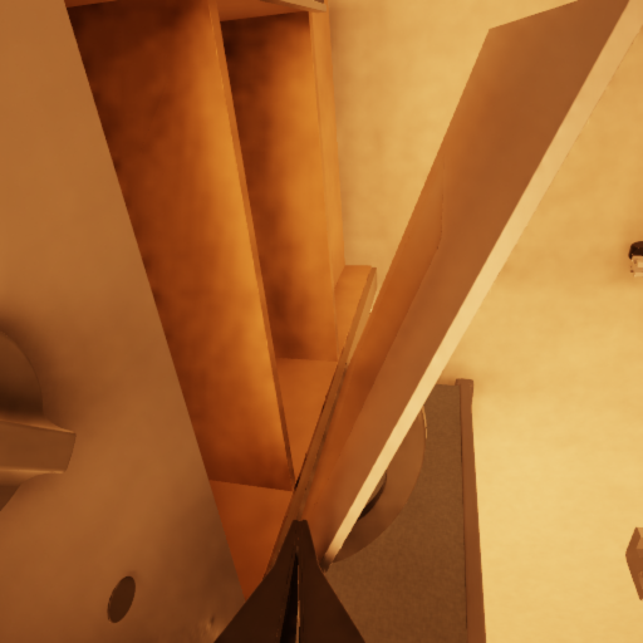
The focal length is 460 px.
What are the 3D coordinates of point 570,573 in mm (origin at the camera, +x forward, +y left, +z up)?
(969, -525, -530)

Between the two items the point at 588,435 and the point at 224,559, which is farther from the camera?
the point at 588,435

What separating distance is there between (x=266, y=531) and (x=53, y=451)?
0.270 metres

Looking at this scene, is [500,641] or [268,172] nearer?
[268,172]

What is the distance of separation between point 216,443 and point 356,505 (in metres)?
0.225

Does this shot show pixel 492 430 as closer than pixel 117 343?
No

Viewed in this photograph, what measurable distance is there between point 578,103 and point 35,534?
149 mm

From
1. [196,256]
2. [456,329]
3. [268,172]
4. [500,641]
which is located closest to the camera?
[456,329]

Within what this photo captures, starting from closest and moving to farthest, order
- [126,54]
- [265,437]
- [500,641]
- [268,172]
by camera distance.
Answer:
[126,54]
[265,437]
[268,172]
[500,641]

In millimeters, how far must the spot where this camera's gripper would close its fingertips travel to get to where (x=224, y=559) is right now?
62

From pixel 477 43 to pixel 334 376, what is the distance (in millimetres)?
425

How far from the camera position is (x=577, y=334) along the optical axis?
27.43 inches

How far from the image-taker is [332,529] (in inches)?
6.61

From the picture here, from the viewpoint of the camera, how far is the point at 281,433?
0.326 meters

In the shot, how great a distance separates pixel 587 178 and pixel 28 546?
2.203 ft

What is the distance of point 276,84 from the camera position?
1.222 ft

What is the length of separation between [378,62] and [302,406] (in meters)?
0.436

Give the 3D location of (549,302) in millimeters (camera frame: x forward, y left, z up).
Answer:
(681, -337, 29)

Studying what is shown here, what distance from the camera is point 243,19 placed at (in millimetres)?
354

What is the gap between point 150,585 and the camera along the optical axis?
0.527 ft

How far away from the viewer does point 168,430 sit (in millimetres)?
168

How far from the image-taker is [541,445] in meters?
0.817

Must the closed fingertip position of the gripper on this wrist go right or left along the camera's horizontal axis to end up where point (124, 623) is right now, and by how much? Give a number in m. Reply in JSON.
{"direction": "left", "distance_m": 0.055}

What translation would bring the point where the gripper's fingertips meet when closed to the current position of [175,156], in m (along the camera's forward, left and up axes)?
(0.058, 0.068, 0.169)

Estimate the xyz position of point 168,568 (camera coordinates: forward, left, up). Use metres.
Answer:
(0.172, 0.057, -0.092)

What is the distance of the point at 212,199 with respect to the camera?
0.246m

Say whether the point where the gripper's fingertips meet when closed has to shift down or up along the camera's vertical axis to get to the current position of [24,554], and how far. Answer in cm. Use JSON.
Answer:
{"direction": "up", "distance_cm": 2.8}
